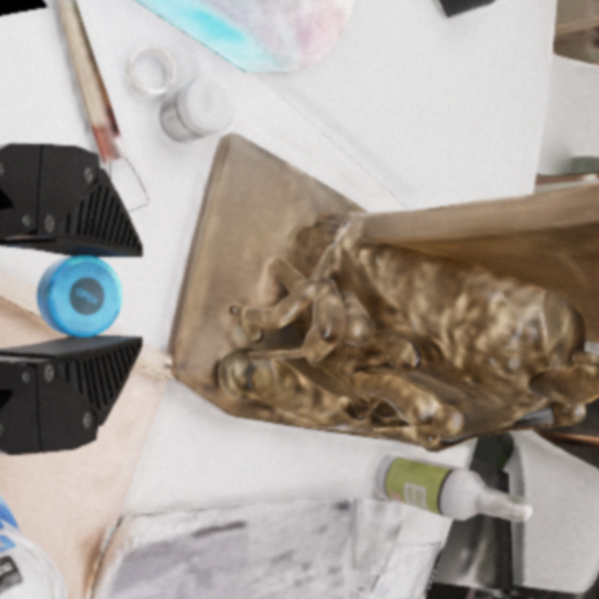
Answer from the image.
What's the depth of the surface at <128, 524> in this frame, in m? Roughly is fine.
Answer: about 0.49m
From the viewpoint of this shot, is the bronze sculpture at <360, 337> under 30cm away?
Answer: nope
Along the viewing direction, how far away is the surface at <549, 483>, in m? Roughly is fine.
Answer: about 1.53m
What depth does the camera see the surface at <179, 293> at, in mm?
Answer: about 546mm
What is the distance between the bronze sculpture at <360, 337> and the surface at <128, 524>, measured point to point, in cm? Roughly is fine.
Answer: about 29cm
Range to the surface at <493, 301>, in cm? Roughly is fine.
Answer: about 54cm
